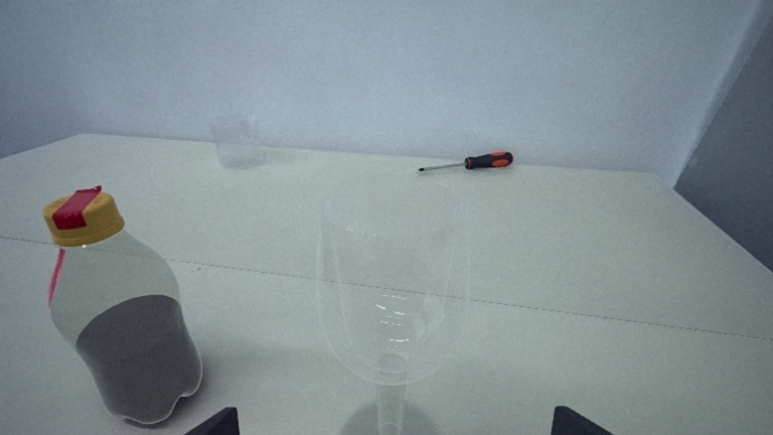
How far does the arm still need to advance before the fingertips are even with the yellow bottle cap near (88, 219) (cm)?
8.8 cm.

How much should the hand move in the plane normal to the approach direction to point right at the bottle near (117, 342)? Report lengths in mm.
149 mm to the left; 32 mm down.

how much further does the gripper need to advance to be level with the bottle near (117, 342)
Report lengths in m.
0.089 m.

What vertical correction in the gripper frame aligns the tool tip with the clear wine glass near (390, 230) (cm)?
3.3 cm up.

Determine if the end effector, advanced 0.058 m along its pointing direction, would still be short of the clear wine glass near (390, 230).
Yep.

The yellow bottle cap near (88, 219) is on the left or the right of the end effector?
Left.

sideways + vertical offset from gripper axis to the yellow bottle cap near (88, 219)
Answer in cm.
15.1 cm to the left; 3.8 cm up.

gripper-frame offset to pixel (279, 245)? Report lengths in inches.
5.2 in to the left; 2.1 in down; 12.7 in forward.

